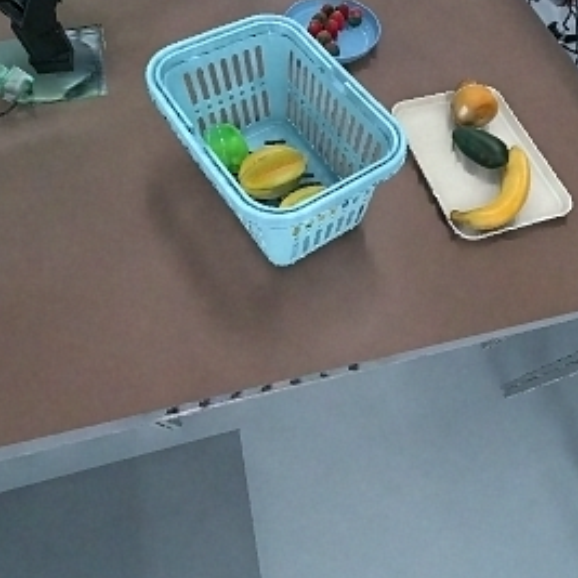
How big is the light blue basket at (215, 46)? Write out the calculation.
Physical size ≈ 33.4 cm
Edges: (213, 30), (357, 222)
Apparent size = √((357 - 213)² + (222 - 30)²) = 240 px
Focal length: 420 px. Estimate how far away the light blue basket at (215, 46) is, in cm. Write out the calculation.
Depth = focal length · physical size / apparent size = 420 · 33.4 / 240 = 58.5 cm
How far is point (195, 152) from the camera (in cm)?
47.7
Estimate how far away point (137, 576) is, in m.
1.020
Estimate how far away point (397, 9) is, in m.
0.928
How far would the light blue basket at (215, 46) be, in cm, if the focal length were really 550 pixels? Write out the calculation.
Depth = focal length · physical size / apparent size = 550 · 33.4 / 240 = 76.5 cm
